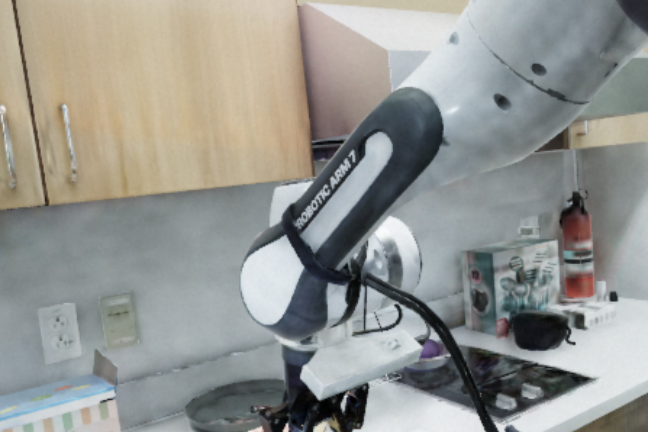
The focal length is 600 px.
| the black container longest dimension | 0.15 meters |
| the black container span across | 0.10 meters |
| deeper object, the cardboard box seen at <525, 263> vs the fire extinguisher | The fire extinguisher |
